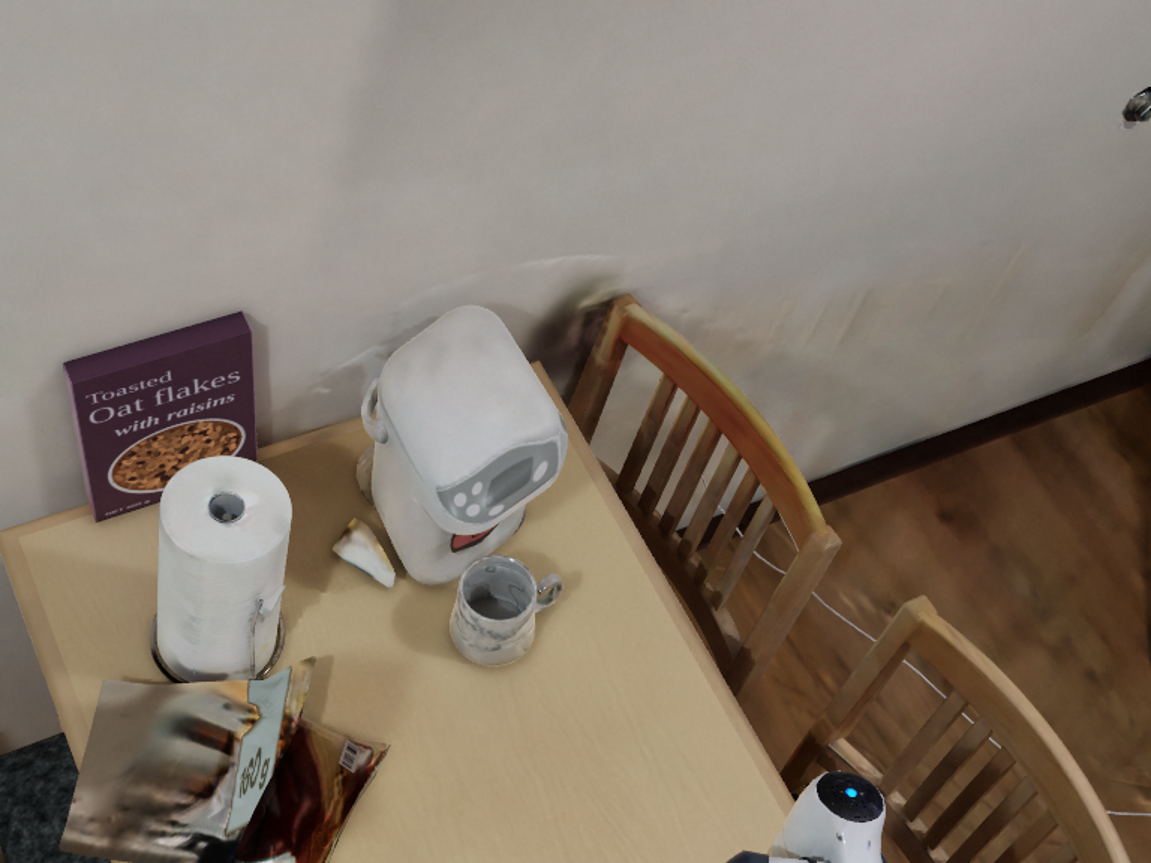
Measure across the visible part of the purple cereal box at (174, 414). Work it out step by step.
Actual size ≈ 21.9 cm
Edge pixels: (76, 443), (254, 392)
Size in pixels = √((254 − 76)² + (443 − 392)²) = 185 px
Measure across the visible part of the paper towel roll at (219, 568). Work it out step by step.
Actual size ≈ 13.8 cm
Edge pixels: (159, 568), (284, 570)
Size in pixels = √((284 − 159)² + (570 − 568)²) = 125 px
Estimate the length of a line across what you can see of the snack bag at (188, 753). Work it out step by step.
Actual size ≈ 21.5 cm
Edge pixels: (91, 728), (272, 776)
Size in pixels = √((272 − 91)² + (776 − 728)²) = 187 px
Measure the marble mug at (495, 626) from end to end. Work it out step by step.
Actual size ≈ 13.6 cm
Edge pixels: (481, 665), (519, 562)
Size in pixels = √((519 − 481)² + (665 − 562)²) = 110 px
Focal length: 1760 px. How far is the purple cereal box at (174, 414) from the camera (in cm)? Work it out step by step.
Distance = focal length × actual size ÷ size in pixels = 1760 × 21.9 ÷ 185 = 208.3 cm
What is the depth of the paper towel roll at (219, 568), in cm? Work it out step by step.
Distance = focal length × actual size ÷ size in pixels = 1760 × 13.8 ÷ 125 = 194.3 cm
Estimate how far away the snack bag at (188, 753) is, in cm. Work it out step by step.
Distance = focal length × actual size ÷ size in pixels = 1760 × 21.5 ÷ 187 = 202.4 cm
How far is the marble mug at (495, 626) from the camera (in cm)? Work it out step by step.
Distance = focal length × actual size ÷ size in pixels = 1760 × 13.6 ÷ 110 = 217.6 cm
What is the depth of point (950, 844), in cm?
295.5
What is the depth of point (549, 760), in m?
2.112
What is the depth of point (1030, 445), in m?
3.468
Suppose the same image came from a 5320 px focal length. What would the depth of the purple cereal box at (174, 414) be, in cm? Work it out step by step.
Distance = focal length × actual size ÷ size in pixels = 5320 × 21.9 ÷ 185 = 629.8 cm
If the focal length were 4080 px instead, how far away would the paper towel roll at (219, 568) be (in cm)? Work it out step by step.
Distance = focal length × actual size ÷ size in pixels = 4080 × 13.8 ÷ 125 = 450.4 cm
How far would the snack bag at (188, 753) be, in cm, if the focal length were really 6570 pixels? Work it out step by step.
Distance = focal length × actual size ÷ size in pixels = 6570 × 21.5 ÷ 187 = 755.4 cm
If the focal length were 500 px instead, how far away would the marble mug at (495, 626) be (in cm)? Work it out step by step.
Distance = focal length × actual size ÷ size in pixels = 500 × 13.6 ÷ 110 = 61.8 cm
